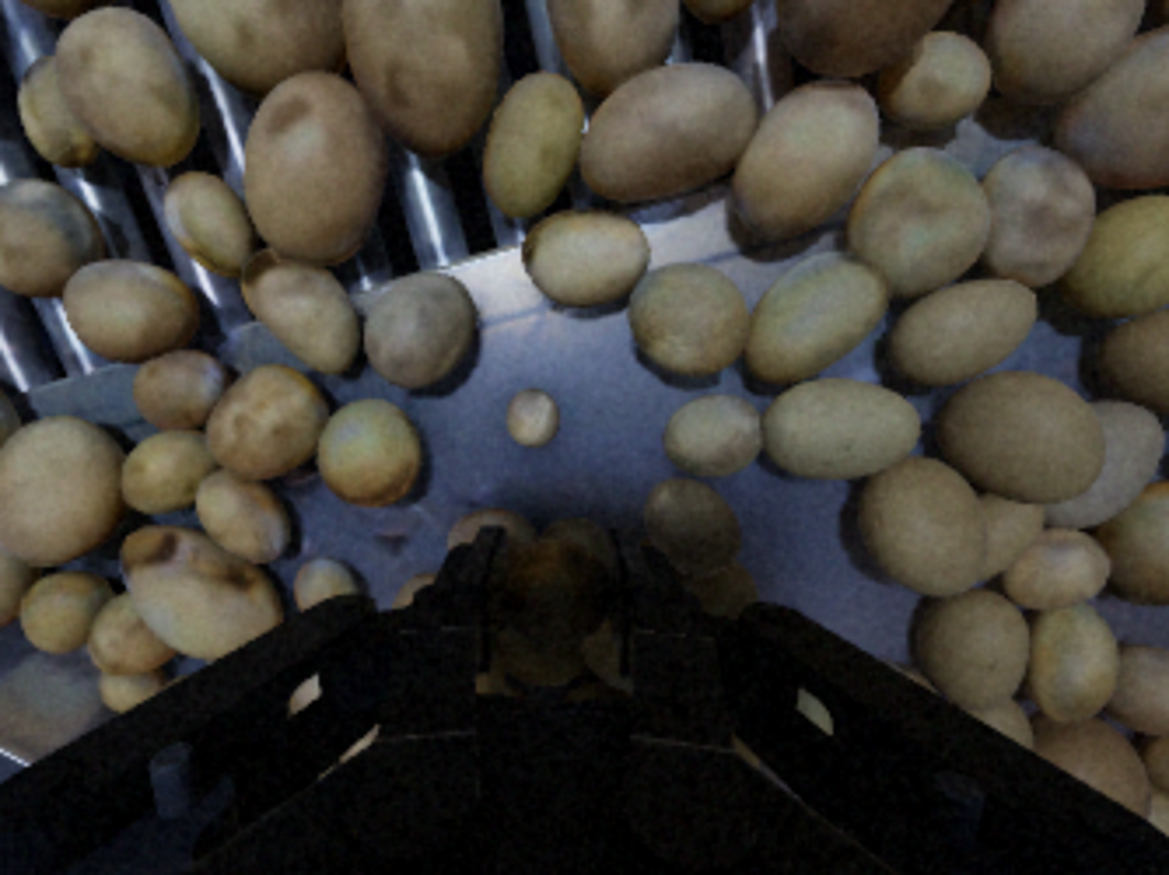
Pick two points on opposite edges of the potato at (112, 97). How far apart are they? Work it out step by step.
Real span ≈ 3.9 cm
Edges: (73, 117), (185, 61)
Span in the image = √((185 - 73)² + (117 - 61)²) = 125 px
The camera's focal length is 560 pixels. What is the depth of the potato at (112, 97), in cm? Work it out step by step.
Distance = focal length · real span / span in the image = 560 · 3.9 / 125 = 17.5 cm
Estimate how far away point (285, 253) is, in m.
0.19
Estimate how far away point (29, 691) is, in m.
0.24
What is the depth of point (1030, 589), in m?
0.20
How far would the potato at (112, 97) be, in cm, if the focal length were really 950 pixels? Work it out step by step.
Distance = focal length · real span / span in the image = 950 · 3.9 / 125 = 29.6 cm
